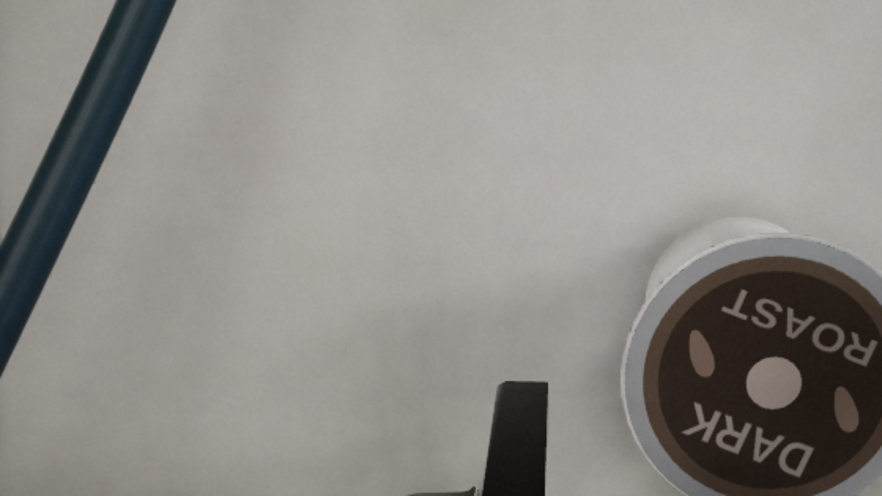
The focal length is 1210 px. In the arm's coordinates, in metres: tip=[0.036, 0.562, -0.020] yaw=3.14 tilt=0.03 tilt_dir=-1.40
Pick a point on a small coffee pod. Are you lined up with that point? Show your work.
Small coffee pod: at (807, 344)
Going straight down, the gripper lands at: (764, 364)
Offset right in the picture: about 0.007 m
Offset up in the picture: about 0.004 m
Picture right, in the arm's axes = (cos(yaw), sin(yaw)) = (cos(3.14), sin(3.14)) = (-1.000, 0.002)
Picture up, in the arm's axes = (-sin(yaw), cos(yaw)) = (-0.002, -1.000)
Move = offset right * picture right + offset up * picture up = 0.007 * (-1.000, 0.002) + 0.004 * (-0.002, -1.000) = (-0.007, -0.004) m
New position = tip + move = (0.036, 0.562) + (-0.007, -0.004) = (0.029, 0.558) m
Length of the move = sqrt((-0.007)^2 + (-0.004)^2) = 0.008 m
Lined up (within 0.02 m)? 0.008 < 0.02, so yes
